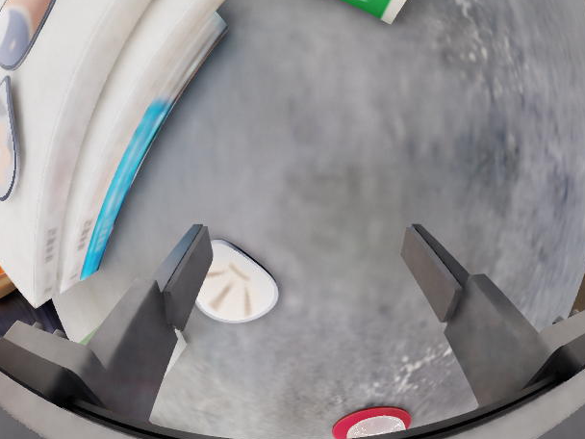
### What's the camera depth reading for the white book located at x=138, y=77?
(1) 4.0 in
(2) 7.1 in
1

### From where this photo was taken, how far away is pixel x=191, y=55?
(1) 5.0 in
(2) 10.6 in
1

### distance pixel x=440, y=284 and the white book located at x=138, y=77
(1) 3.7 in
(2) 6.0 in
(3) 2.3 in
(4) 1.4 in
2

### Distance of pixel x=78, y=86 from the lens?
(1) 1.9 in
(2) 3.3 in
2

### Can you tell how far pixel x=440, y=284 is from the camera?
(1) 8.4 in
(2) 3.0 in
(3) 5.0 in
2

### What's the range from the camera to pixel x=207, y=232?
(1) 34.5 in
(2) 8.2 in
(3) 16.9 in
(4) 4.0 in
4

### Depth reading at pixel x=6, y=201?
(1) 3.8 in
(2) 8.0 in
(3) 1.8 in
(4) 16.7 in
1

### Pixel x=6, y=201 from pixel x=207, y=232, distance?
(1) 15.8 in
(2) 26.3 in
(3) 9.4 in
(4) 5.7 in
4

